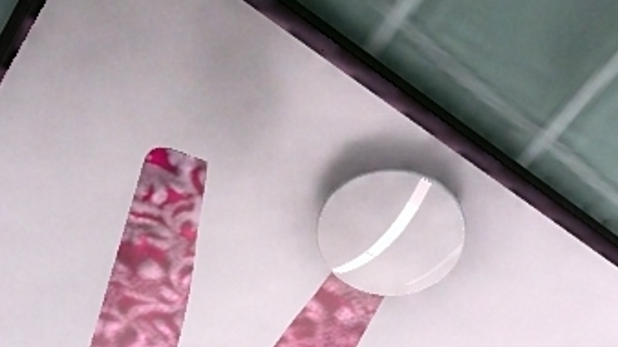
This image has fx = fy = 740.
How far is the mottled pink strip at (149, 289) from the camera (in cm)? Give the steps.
True size ≈ 1.7 cm
Edge pixels: (109, 278), (188, 300)
Size in the image = √((188 - 109)² + (300 - 278)²) = 82 px
Depth = focal length · true size / size in the image = 740 · 1.7 / 82 = 15.3 cm
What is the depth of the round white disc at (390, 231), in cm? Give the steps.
True size ≈ 2.9 cm
Edge pixels: (314, 231), (465, 231)
Size in the image = 465 - 314 = 151 px
Depth = focal length · true size / size in the image = 740 · 2.9 / 151 = 14.2 cm
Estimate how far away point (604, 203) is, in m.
0.16
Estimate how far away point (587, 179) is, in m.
0.15
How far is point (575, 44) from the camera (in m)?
0.14
